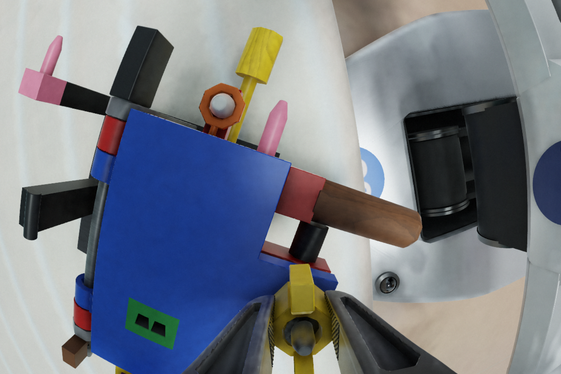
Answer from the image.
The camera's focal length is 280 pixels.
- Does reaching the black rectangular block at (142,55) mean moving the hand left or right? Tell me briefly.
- Left, judging by the image.
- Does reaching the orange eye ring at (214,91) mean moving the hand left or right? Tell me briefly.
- Left, judging by the image.
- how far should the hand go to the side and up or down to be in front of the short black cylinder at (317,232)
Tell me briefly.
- Go 0.8 centimetres right and 2.1 centimetres up.
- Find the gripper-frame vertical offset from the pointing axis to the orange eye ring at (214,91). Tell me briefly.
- 7.9 centimetres up in the wrist view.
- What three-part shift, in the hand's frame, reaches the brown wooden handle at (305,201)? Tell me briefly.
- It needs 0.3 centimetres right, 3.5 centimetres up and 2.6 centimetres forward.
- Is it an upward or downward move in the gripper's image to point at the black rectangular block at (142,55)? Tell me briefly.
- Move the hand up.
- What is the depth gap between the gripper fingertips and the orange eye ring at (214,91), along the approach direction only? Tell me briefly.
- 2.0 centimetres.
